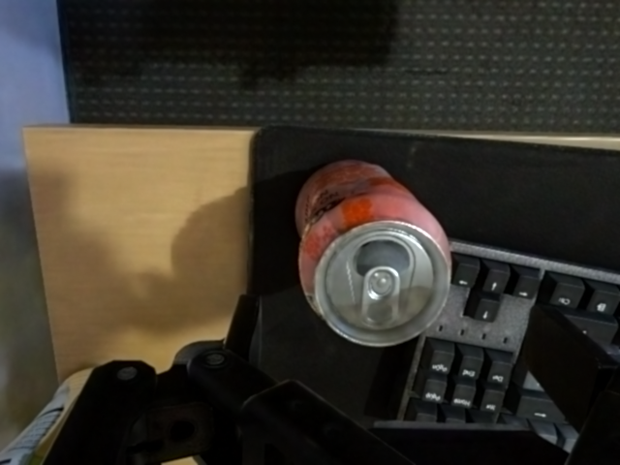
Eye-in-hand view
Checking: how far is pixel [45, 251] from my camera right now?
0.319 metres
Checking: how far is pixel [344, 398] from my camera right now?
0.346 metres
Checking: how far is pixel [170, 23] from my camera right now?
0.995 metres
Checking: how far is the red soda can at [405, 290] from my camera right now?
0.196 metres
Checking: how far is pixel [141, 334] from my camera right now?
0.336 metres
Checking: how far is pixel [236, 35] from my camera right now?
1.002 metres
